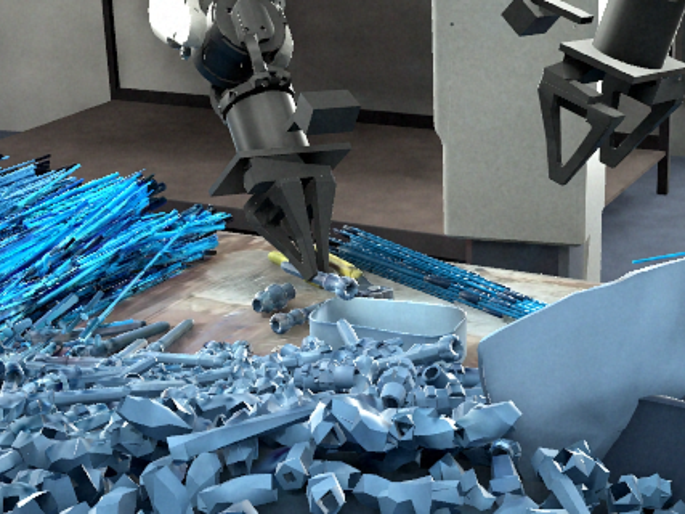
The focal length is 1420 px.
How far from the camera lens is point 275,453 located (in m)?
0.82

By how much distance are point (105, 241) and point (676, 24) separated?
1.709 feet

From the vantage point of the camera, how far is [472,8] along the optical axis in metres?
1.56

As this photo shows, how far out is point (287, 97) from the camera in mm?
1155

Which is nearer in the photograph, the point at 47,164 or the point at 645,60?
the point at 645,60

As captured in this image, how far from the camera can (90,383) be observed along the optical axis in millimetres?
1037

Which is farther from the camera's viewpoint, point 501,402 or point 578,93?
point 578,93

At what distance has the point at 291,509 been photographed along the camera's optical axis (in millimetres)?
756

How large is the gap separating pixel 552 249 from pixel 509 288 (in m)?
0.41

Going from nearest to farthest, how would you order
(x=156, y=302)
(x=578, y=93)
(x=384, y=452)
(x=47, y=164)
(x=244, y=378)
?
(x=384, y=452) < (x=244, y=378) < (x=578, y=93) < (x=156, y=302) < (x=47, y=164)

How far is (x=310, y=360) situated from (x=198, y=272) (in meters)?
0.36

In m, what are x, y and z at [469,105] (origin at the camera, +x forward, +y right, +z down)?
(1.599, 0.142, -0.170)

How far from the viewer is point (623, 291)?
81.7cm

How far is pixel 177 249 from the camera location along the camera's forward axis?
4.424ft

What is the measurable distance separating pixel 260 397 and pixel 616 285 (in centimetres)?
22.7

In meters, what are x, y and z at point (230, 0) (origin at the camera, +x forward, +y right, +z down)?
(1.165, -0.092, -0.209)

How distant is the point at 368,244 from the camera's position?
4.428 ft
